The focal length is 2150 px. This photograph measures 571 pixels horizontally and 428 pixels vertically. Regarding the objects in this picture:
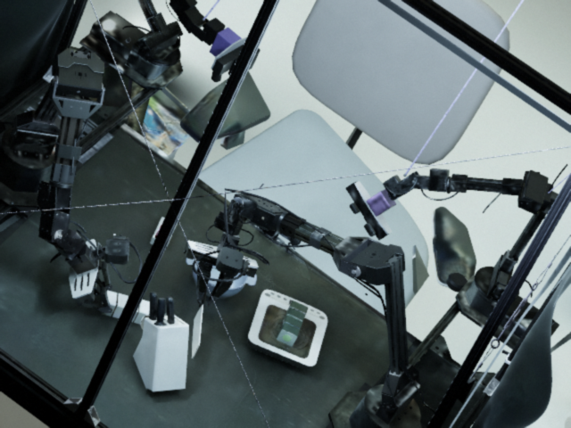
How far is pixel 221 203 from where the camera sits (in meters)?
4.748

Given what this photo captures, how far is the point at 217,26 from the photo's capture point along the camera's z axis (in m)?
4.756

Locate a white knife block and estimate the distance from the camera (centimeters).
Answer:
(167, 359), 427.0 centimeters

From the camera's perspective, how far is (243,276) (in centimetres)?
456.6

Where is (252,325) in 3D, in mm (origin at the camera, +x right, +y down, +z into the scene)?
(-68, 232, 4481)

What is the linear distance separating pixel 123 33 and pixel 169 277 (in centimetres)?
68.9

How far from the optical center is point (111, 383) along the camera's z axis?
4284mm

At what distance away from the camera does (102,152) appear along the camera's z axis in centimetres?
472.8

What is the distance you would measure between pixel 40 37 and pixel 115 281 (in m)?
0.593

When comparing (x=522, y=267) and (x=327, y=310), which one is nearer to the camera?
(x=522, y=267)

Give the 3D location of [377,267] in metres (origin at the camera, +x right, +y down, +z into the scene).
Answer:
(0.179, 0.103, 4.159)

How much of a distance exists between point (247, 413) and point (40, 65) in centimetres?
99.1

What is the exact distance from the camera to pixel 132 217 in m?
4.623

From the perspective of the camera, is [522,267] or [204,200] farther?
[204,200]

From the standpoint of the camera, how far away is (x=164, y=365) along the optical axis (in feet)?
14.010

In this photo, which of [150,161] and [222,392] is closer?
[222,392]

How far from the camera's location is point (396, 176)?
4635 millimetres

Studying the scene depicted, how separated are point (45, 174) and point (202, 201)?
0.399 metres
